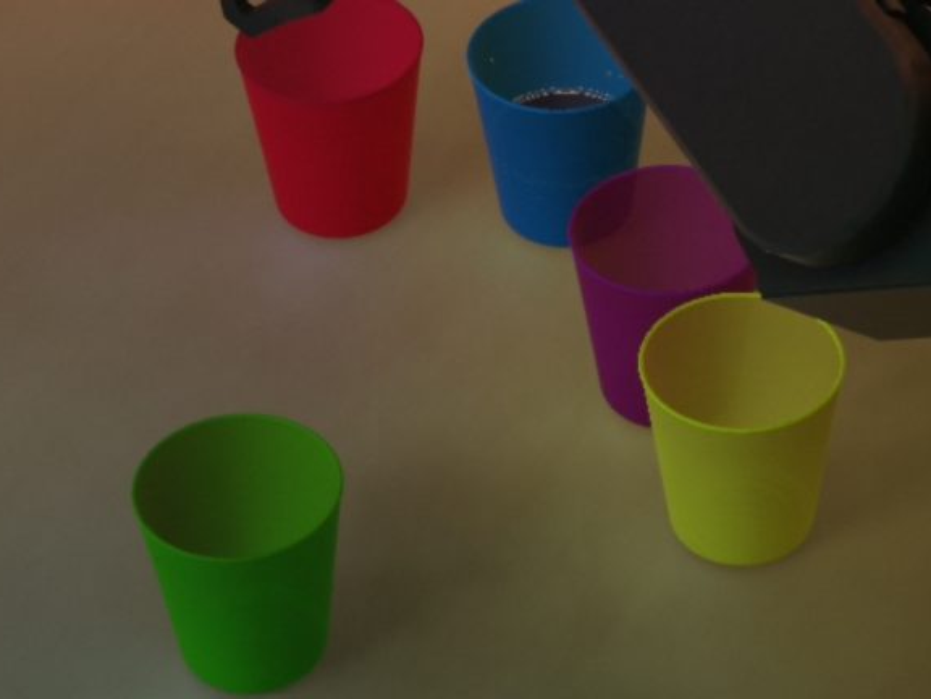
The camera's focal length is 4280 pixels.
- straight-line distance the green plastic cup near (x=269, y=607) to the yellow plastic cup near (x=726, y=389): 21 cm
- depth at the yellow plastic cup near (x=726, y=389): 164 cm
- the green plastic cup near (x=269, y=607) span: 10 cm
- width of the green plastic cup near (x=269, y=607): 7 cm
